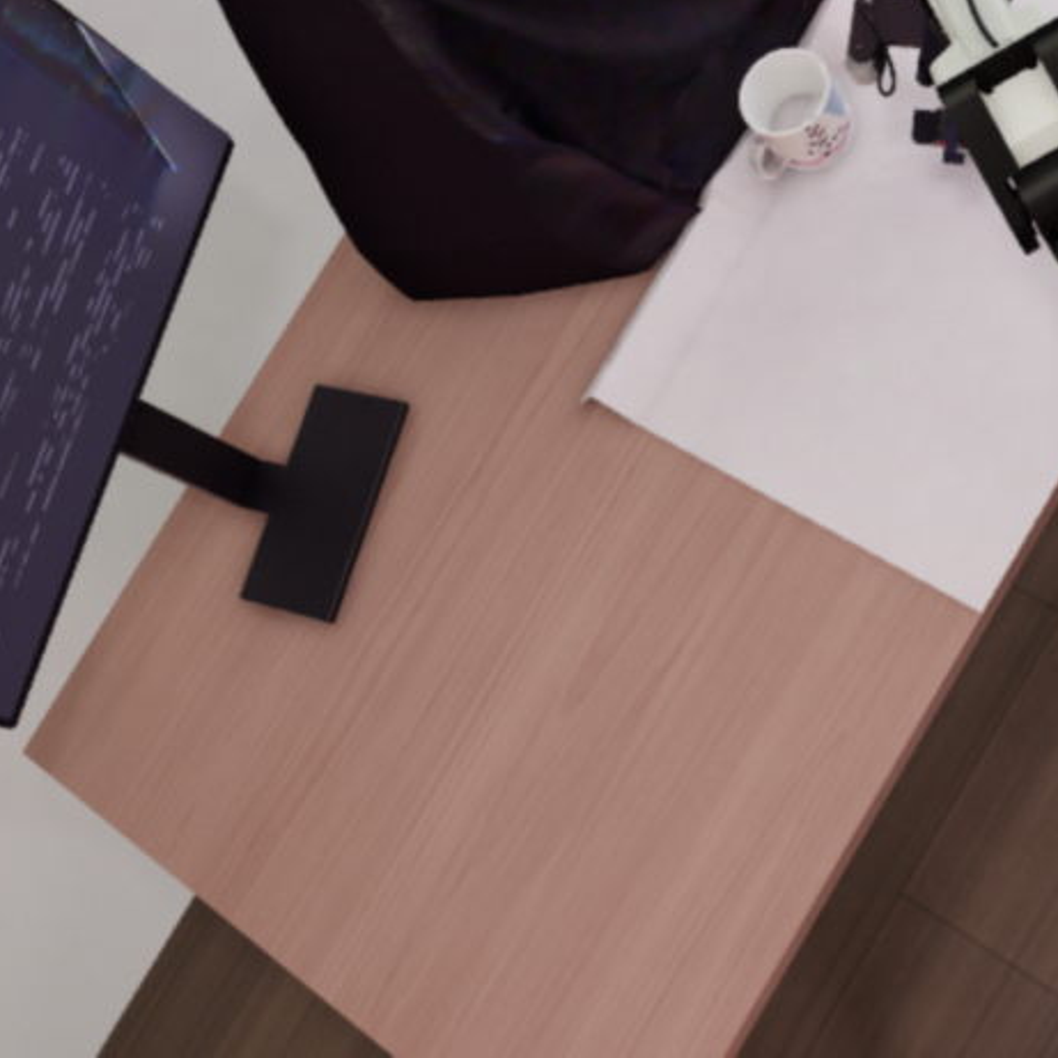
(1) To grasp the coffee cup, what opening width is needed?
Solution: 0.09 meters
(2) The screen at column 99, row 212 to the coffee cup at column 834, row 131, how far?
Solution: 0.63 meters
